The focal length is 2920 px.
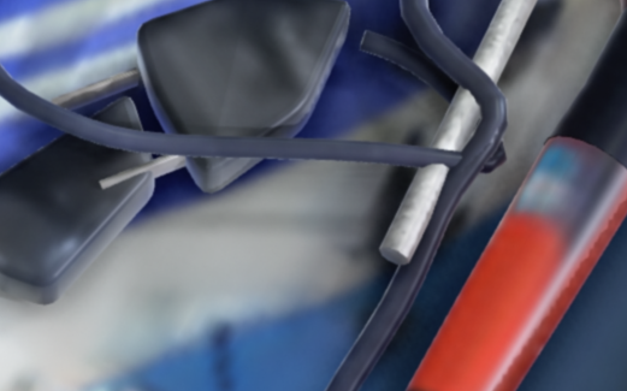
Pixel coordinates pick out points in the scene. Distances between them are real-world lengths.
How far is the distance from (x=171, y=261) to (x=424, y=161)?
0.175 ft

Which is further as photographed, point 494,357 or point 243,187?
point 243,187

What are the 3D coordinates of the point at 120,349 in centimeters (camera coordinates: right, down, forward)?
(-3.7, 3.0, 56.0)

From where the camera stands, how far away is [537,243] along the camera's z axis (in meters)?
0.548

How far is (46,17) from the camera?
589 mm

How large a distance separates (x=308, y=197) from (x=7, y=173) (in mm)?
60

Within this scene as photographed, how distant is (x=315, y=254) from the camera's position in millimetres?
571

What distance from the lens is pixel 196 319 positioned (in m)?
0.564

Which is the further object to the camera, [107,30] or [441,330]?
[107,30]

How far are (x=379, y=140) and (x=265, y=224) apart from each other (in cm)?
3.0

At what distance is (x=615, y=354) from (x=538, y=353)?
22mm

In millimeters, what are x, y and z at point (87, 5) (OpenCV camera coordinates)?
(-46, -38, 591)

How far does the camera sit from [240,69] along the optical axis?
57.1 cm

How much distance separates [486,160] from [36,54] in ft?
0.309

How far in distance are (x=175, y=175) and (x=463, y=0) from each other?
71 millimetres

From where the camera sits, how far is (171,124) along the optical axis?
56.8 centimetres

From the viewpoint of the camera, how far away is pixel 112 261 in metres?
0.568

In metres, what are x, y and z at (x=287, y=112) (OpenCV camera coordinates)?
(-0.005, -0.016, 0.568)

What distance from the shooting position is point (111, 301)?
0.564 metres

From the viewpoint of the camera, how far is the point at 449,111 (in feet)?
1.860

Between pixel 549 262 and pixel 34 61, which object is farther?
pixel 34 61
